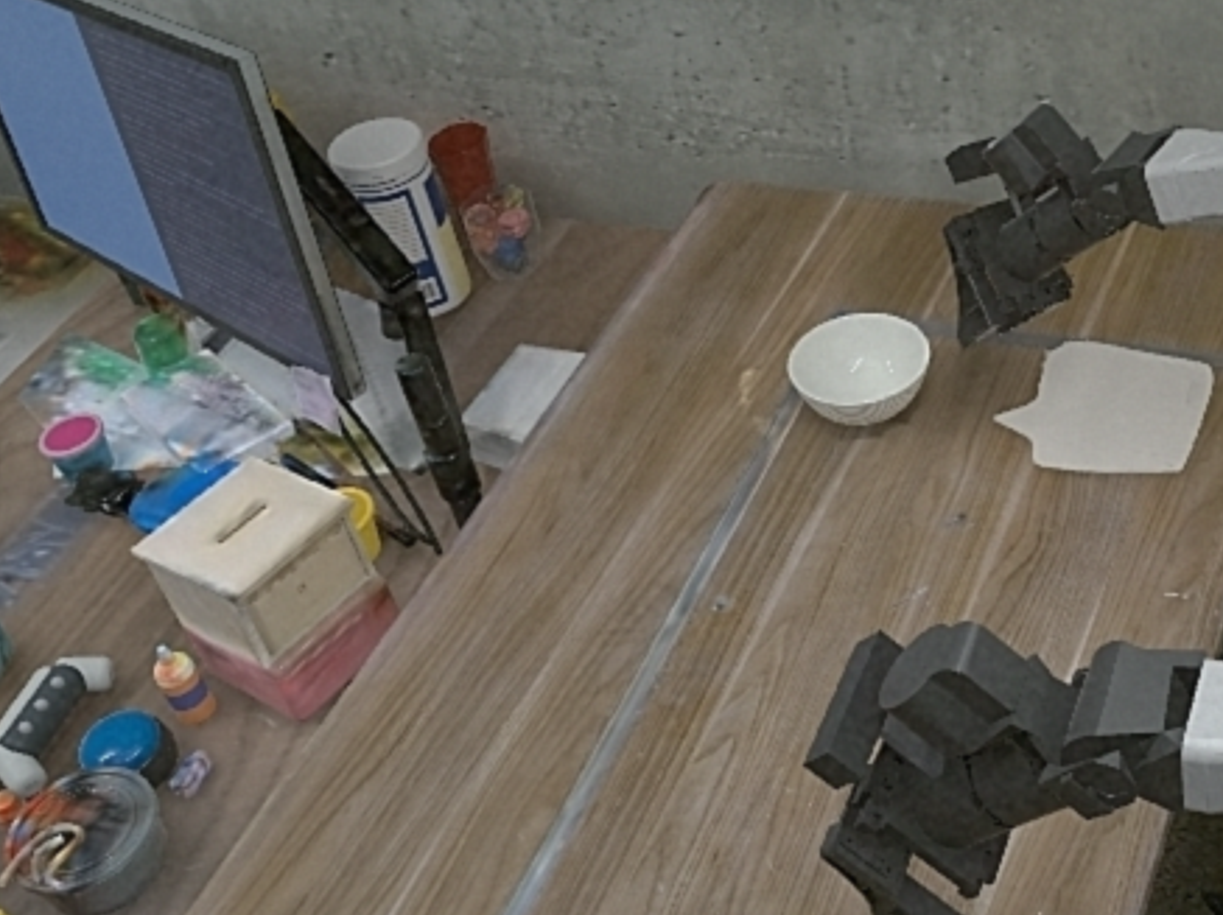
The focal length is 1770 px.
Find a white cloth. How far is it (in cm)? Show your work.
Location: (1118, 409)
Opposite edges: (1033, 401), (1203, 418)
Apparent size = sqrt((1203 - 1033)**2 + (418 - 401)**2) = 171 px
Physical size ~ 16.6 cm
Distance = focal length * physical size / apparent size = 1770 * 16.6 / 171 = 171.8 cm
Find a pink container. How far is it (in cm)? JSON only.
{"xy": [348, 642], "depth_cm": 169.7}
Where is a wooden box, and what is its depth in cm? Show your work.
Location: (275, 583)
Opposite edges: (210, 487), (316, 623)
Apparent size = sqrt((316 - 210)**2 + (623 - 487)**2) = 172 px
Physical size ~ 16.6 cm
Distance = focal length * physical size / apparent size = 1770 * 16.6 / 172 = 170.8 cm
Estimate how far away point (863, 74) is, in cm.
196.9
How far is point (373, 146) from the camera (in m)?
2.039
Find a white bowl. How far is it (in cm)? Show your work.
Location: (852, 356)
Opposite edges: (789, 369), (926, 369)
Apparent size = 926 - 789 = 137 px
Physical size ~ 13.6 cm
Distance = focal length * physical size / apparent size = 1770 * 13.6 / 137 = 175.7 cm
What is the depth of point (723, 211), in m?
2.085
